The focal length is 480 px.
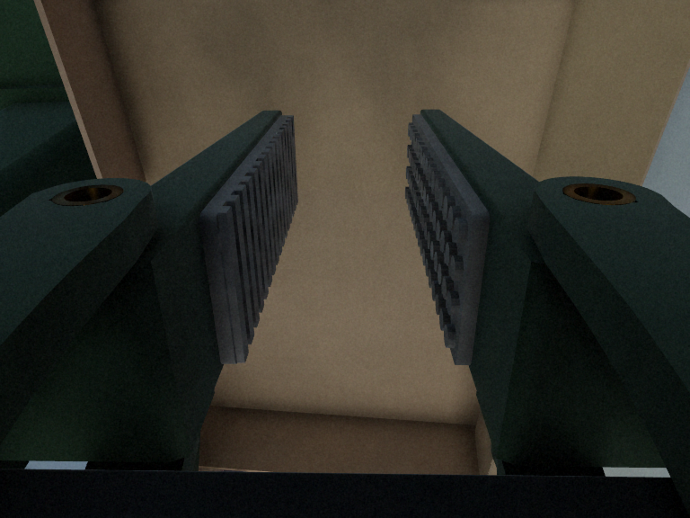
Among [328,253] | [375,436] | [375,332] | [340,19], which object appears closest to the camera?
[340,19]

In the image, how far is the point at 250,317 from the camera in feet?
0.225

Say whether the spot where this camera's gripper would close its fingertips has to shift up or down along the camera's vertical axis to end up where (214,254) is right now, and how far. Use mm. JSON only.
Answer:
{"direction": "down", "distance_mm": 23}

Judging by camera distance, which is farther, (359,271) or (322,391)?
(322,391)

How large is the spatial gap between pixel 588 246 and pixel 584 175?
0.130 m

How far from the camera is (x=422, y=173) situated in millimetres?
96

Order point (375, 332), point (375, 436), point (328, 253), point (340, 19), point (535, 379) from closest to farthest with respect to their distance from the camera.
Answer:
point (535, 379), point (340, 19), point (328, 253), point (375, 332), point (375, 436)

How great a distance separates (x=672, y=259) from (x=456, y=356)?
3.5 cm

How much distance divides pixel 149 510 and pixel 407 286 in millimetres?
179

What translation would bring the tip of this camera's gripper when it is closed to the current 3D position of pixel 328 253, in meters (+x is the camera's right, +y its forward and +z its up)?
(-0.008, 0.073, -0.021)

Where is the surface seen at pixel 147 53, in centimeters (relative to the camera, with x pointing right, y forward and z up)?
(-6.2, 15.2, 6.4)

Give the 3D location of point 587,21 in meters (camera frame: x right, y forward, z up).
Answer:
(0.066, 0.131, 0.064)

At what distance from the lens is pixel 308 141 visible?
0.538 ft

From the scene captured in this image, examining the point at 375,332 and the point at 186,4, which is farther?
the point at 375,332

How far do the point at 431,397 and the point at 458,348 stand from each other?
7.32 inches

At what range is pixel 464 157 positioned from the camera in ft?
0.242

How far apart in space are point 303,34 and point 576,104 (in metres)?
0.083

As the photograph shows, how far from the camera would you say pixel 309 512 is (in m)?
0.021

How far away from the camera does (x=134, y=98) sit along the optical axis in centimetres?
16.1

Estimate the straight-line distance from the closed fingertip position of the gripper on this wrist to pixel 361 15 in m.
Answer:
0.051

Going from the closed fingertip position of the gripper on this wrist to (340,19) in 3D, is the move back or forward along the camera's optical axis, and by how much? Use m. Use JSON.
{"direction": "forward", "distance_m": 0.023}

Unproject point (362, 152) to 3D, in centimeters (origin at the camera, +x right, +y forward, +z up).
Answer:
(0.6, 16.5, 3.6)

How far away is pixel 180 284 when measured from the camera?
0.163 ft

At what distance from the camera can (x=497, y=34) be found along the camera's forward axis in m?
0.139

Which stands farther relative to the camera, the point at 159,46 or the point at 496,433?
the point at 159,46

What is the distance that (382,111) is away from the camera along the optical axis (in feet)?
0.511

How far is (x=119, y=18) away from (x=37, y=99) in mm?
555
